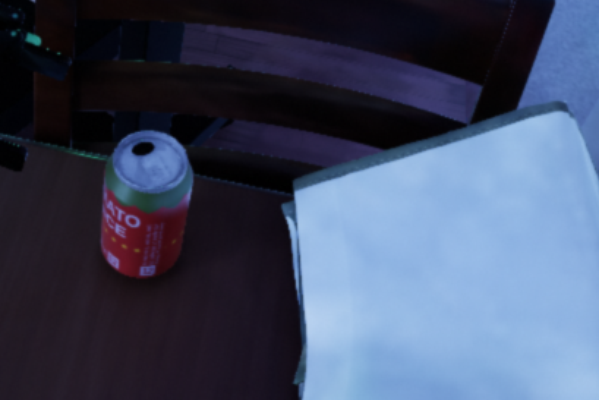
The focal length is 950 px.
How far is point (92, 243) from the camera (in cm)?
78.6
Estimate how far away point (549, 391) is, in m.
0.595
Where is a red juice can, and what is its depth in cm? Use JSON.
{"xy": [144, 220], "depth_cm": 69.6}
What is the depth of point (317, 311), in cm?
72.1
